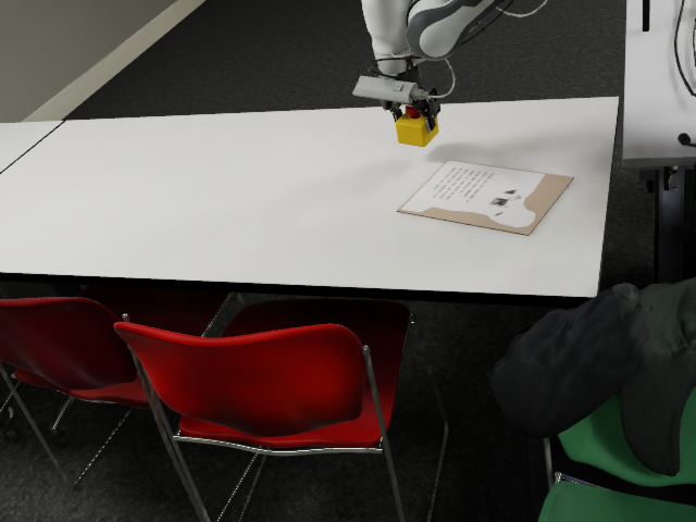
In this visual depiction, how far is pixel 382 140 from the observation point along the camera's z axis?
1927 mm

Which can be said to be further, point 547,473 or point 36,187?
point 36,187

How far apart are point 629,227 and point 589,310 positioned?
158.5cm

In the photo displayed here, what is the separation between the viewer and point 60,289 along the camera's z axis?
7.511ft

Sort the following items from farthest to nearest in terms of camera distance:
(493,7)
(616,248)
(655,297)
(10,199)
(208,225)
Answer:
(616,248) > (10,199) > (208,225) > (493,7) > (655,297)

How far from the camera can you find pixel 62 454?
7.643 feet

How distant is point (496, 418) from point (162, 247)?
98.6 cm

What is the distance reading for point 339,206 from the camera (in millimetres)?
1716

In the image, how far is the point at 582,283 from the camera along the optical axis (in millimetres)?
1352

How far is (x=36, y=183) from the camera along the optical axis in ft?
6.95

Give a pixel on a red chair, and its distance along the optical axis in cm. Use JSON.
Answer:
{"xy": [285, 393], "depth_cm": 144.8}

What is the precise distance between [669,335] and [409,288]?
1.448 ft

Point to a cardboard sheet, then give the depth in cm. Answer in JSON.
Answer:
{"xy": [505, 209], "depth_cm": 157.5}

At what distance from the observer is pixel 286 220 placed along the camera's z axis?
1711 millimetres

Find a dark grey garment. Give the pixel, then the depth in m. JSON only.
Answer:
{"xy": [644, 395], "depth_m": 1.211}

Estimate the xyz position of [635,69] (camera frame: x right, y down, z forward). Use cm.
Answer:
(68.8, -45.9, 193.2)

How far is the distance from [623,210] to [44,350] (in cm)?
195.1

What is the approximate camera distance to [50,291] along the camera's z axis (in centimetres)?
307.1

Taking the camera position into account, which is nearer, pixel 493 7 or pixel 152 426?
pixel 493 7

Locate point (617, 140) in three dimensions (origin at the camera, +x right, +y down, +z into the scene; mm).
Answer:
(1057, -472, 3169)
